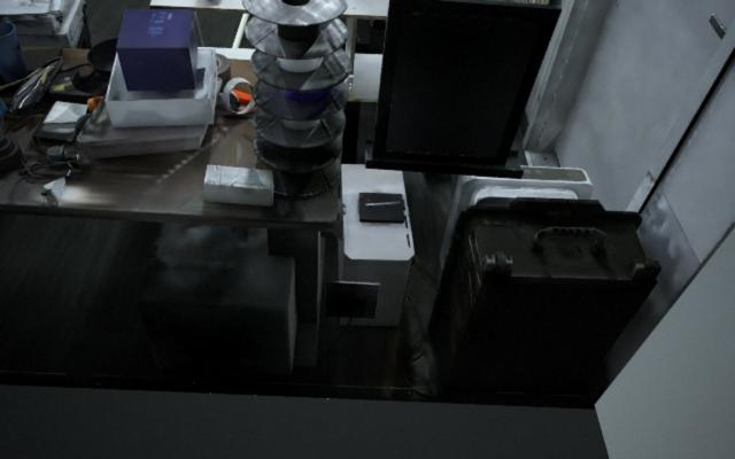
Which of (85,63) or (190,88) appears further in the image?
(85,63)

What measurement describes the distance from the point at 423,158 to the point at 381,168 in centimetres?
8.5

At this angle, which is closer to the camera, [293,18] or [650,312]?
[293,18]

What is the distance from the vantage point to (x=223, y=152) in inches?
54.92

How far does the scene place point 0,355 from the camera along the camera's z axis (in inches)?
70.31

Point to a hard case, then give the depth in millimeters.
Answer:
(501, 284), 1407 millimeters

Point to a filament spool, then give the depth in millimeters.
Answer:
(327,95), 1230 millimeters

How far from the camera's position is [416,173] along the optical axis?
250.6 centimetres

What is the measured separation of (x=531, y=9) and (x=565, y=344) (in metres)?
1.030

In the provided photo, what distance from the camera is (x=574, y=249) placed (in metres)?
1.460

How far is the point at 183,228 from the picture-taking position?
5.610 feet

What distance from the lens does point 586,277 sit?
1400mm

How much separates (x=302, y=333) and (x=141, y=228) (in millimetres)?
777

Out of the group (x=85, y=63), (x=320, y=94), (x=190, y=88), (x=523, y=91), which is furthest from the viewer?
(x=85, y=63)

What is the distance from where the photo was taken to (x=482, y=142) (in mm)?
1107

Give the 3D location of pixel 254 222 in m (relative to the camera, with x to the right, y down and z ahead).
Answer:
(-0.247, -0.016, 1.261)

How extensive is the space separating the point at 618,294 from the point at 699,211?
271mm

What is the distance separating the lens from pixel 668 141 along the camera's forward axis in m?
1.460

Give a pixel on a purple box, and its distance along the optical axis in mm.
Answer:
(160, 52), 1237 mm

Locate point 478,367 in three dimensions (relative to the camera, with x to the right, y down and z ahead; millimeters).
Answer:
(327, 408, 1705)
